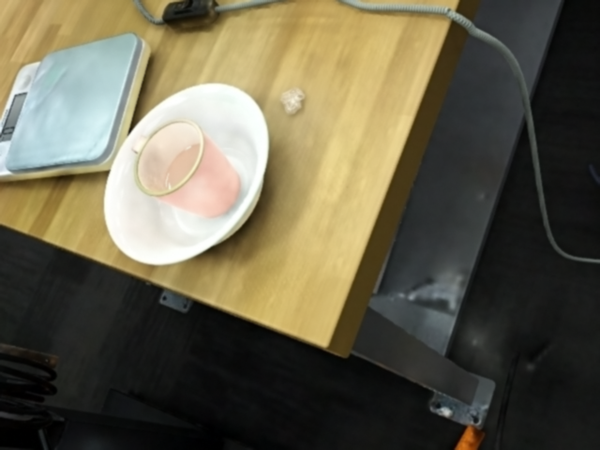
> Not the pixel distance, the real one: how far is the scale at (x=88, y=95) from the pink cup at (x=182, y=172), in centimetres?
19.5 centimeters or so.
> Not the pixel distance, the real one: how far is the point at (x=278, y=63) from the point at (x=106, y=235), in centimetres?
22.6 centimeters or so.
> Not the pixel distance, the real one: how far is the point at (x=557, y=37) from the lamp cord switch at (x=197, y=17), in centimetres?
91.3 centimeters or so.
